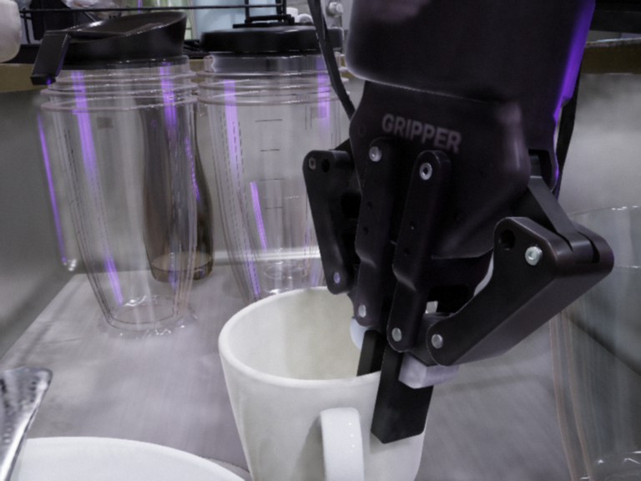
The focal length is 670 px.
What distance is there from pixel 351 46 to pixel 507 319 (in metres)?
0.095

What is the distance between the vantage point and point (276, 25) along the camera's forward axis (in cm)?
42.8

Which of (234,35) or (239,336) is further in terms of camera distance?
(234,35)

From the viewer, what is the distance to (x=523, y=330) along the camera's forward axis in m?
0.207

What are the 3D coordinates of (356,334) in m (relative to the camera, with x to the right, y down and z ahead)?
(0.014, 0.036, 0.255)

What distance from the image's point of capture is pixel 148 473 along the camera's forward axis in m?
0.221

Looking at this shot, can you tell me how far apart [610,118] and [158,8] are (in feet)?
1.344

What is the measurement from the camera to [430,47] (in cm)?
18.5

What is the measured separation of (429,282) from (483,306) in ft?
0.088

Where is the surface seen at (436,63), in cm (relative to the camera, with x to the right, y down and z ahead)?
(3.2, -4.9, 18.6)

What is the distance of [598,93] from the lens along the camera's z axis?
444 mm

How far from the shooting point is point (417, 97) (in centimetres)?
21.9

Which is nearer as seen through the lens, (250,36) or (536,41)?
(536,41)

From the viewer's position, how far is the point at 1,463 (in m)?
0.209

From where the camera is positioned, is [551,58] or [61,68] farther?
[61,68]

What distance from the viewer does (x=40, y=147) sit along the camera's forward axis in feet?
1.900

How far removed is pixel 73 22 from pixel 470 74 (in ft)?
1.981
